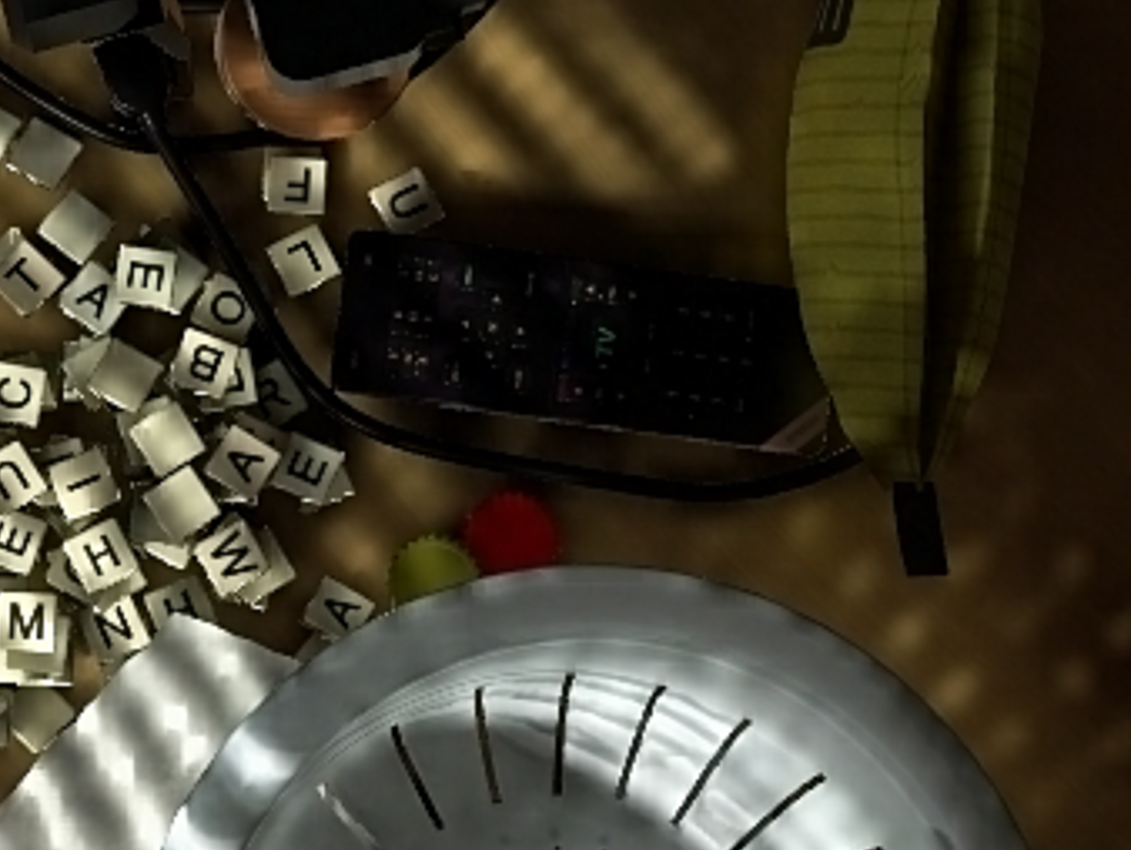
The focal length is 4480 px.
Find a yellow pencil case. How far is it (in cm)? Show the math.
Position in the image: (888, 155)
Edge pixels: (786, 179), (1016, 211)
Size in the image = √((1016 - 786)² + (211 - 179)²) = 232 px
Real size ≈ 7.6 cm
Distance from the camera = focal length · real size / size in the image = 4480 · 7.6 / 232 = 146.8 cm
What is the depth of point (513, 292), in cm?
143.9
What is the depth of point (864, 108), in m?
1.433
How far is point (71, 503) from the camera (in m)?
1.422
